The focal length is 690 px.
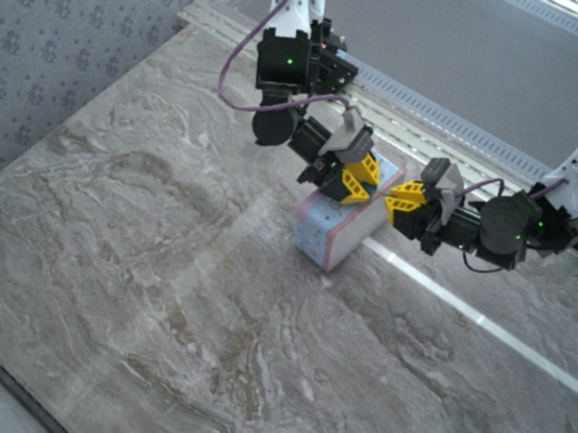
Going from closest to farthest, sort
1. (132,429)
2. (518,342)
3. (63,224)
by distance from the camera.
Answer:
(132,429)
(518,342)
(63,224)

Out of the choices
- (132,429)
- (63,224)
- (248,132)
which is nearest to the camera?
(132,429)

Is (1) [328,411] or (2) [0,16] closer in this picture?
(1) [328,411]

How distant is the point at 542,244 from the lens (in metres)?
0.911

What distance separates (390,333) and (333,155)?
0.960 ft

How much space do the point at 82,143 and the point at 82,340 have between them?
39.1 cm

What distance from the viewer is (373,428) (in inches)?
38.52

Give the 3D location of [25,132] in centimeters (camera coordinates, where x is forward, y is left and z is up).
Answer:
(128.5, 49.8, 15.9)

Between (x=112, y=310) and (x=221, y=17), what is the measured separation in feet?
2.240

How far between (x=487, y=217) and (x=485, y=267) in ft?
0.903

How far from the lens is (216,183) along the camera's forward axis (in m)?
1.207

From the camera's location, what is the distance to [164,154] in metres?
1.243

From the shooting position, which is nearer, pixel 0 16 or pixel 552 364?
pixel 552 364

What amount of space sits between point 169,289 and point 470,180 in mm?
551

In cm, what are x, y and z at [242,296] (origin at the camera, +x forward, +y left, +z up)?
(109.0, 7.4, -12.7)

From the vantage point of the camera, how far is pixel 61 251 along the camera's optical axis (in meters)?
1.135

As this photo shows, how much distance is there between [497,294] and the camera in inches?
42.85

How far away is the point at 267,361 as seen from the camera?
3.387 ft

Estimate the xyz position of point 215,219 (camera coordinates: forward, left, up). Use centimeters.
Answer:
(116.7, 12.6, -0.5)

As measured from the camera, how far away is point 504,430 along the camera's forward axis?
3.203 feet

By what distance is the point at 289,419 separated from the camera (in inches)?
38.79

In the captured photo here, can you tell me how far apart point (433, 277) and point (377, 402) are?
0.227 metres
